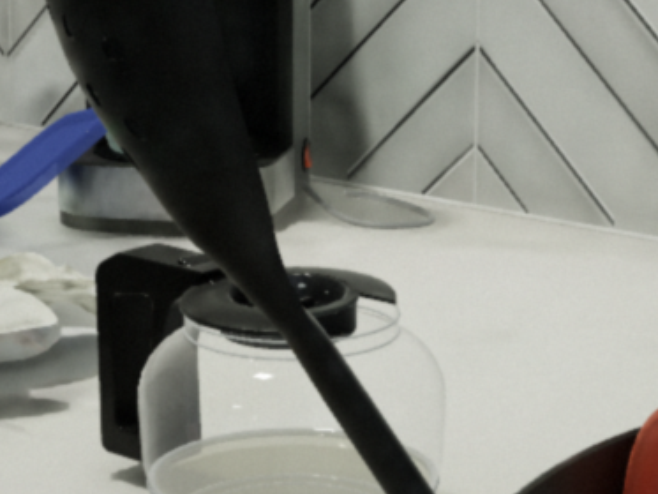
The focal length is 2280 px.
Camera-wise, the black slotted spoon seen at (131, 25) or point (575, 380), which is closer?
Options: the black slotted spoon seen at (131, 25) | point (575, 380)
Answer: the black slotted spoon seen at (131, 25)
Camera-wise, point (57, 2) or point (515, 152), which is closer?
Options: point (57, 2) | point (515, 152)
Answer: point (57, 2)
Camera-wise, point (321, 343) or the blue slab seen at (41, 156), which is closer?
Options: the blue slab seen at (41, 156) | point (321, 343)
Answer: point (321, 343)
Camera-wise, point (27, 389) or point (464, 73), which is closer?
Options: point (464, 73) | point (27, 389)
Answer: point (27, 389)
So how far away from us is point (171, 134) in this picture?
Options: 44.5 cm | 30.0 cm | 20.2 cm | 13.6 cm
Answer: 44.5 cm
